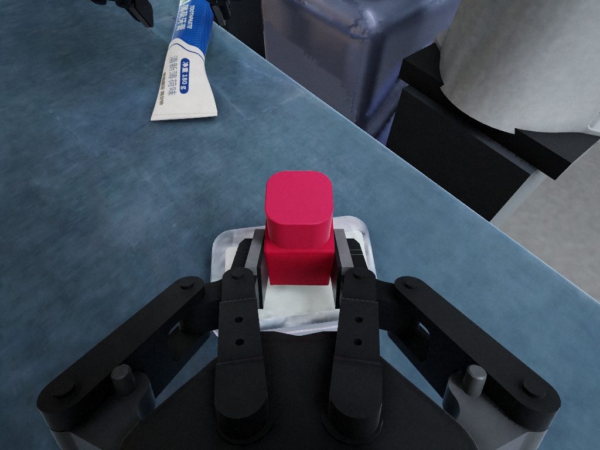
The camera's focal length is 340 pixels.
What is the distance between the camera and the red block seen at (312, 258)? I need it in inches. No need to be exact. 6
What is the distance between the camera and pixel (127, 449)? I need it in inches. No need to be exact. 3
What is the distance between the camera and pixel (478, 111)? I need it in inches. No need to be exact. 11
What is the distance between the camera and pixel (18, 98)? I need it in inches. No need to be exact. 13
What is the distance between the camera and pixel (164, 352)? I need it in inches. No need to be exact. 4
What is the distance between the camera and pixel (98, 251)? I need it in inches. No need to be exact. 9
